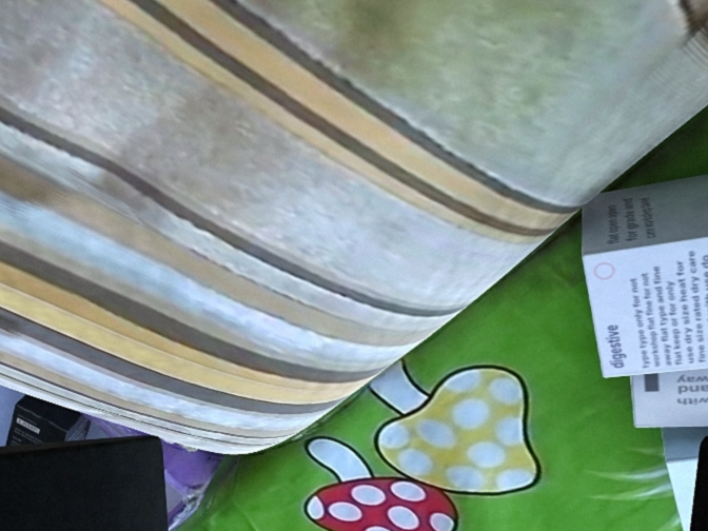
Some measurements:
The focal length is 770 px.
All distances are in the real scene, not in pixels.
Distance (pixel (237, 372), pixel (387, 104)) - 98 mm
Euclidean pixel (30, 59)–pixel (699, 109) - 153 mm
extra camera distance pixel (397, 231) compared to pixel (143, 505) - 100 mm
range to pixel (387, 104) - 153 mm
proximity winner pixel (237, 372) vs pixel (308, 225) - pixel (308, 225)
